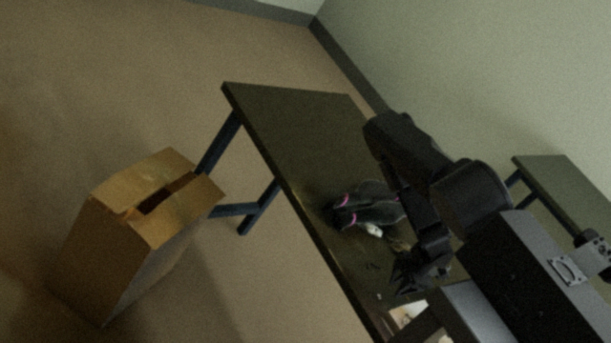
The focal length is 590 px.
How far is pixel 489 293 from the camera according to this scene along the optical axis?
3.260ft

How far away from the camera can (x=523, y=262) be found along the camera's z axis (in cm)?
95.1

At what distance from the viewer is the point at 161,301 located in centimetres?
217.4

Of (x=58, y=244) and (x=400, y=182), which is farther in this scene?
(x=58, y=244)

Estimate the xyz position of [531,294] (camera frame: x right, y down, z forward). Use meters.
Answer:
(0.362, 0.198, 0.942)

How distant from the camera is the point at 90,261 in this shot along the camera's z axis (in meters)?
1.83

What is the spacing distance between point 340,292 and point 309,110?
104.0cm

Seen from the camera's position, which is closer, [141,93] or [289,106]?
[289,106]

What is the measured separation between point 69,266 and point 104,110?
3.505ft

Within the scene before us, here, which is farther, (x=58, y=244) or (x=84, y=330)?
(x=58, y=244)

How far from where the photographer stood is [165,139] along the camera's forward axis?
283.9 cm

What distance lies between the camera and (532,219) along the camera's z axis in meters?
1.04

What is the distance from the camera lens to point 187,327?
2.16 m

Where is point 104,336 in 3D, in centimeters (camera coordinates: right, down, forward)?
(-66.8, 55.1, 195.2)

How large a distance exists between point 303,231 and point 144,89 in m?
1.10

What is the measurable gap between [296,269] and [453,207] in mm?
1742

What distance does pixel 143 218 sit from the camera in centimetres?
174.6

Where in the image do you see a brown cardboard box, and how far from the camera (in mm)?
(105, 244), 1779 mm
